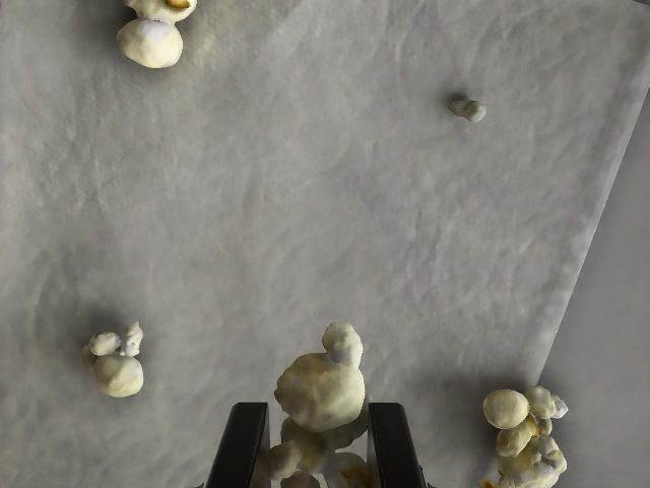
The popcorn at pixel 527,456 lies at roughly twenty centimetres from the camera.
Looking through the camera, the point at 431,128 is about nineteen centimetres away.
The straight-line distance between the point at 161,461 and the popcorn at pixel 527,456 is eleven centimetres.
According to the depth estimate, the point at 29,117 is nineteen centimetres from the camera.
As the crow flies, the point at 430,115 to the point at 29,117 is eleven centimetres.
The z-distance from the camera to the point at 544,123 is nineteen centimetres.
